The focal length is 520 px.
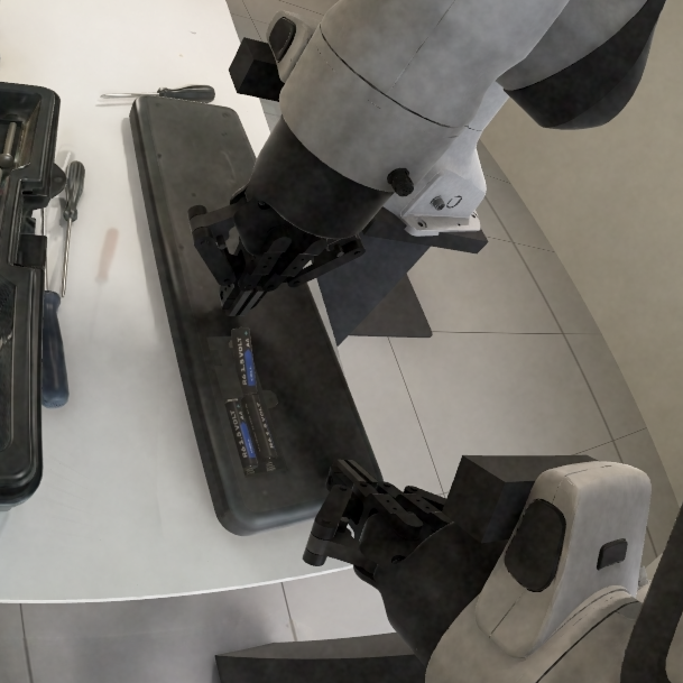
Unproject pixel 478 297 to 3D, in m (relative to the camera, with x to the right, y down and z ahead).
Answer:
(0.592, -0.179, 2.179)

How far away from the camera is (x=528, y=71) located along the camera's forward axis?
0.818 feet

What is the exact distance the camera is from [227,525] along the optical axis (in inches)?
12.62

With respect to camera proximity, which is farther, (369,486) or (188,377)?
(188,377)

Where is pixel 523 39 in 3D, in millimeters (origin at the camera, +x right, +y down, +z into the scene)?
(78, -119, 177)

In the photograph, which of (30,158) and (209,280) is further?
(209,280)

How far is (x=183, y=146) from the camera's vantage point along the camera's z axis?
0.470 m

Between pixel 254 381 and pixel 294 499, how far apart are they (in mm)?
90

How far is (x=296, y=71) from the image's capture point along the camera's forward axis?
0.222m

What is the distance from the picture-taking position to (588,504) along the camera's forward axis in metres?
0.164

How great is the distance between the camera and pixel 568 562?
15.8 centimetres

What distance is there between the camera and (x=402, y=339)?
1779mm

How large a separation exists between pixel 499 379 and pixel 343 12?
188.0cm

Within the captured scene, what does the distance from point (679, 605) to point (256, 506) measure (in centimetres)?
25.8

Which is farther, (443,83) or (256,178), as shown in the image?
(256,178)

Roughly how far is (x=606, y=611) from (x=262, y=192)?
25.2 centimetres

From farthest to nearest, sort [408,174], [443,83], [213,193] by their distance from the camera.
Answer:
[213,193]
[408,174]
[443,83]

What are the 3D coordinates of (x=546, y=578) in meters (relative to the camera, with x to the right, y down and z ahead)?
(0.073, 0.083, 0.160)

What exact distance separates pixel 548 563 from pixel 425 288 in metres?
1.889

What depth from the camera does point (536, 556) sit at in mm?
169

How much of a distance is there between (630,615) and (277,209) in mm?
247

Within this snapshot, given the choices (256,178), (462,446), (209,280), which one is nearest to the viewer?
(256,178)

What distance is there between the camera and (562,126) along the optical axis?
273mm
